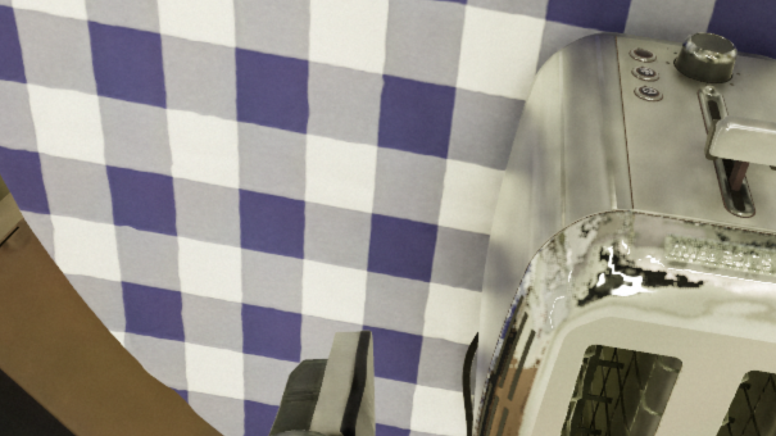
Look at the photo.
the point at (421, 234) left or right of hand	left
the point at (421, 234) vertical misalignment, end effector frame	down: 8.8 cm
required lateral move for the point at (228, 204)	left
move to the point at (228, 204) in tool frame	left: 15.8 cm, then down: 7.3 cm, then forward: 33.9 cm
